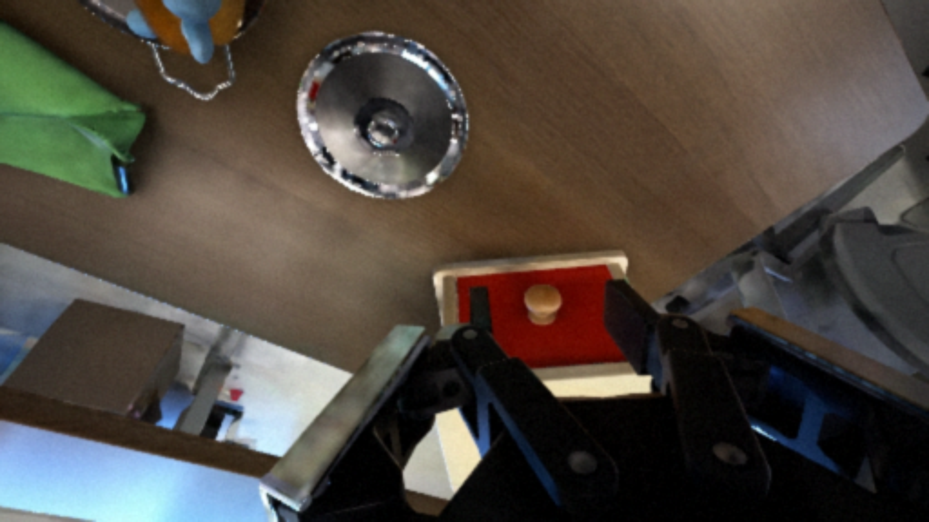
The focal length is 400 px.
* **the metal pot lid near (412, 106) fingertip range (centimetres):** 13.6
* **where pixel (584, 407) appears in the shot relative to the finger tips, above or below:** below
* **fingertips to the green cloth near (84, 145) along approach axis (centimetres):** 9.0
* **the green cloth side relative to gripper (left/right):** left
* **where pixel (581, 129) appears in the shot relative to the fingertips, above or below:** above
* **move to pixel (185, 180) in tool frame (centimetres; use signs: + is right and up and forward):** (-21.2, 3.6, 10.7)
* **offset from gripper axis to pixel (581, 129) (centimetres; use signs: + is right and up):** (3.8, 6.7)
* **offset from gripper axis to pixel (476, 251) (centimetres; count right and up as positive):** (-2.4, -2.1)
